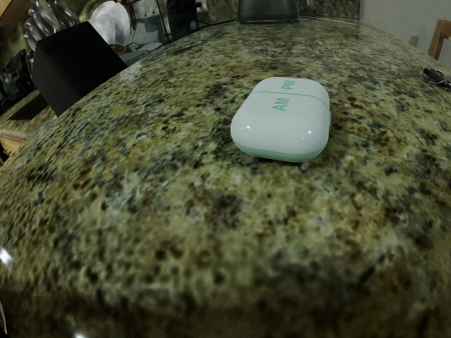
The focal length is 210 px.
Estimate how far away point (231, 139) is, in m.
0.11
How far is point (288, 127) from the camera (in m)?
0.08
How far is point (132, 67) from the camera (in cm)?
27.8
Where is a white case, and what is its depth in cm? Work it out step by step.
Position in the image: (287, 104)
Endpoints: (236, 112), (330, 124)
Size in the image = √((330 − 236)² + (124 − 112)²) = 95 px
Actual size ≈ 4.1 cm
Depth = focal length × actual size ÷ size in the image = 210 × 4.1 ÷ 95 = 9.1 cm
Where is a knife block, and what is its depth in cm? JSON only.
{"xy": [55, 74], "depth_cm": 22.9}
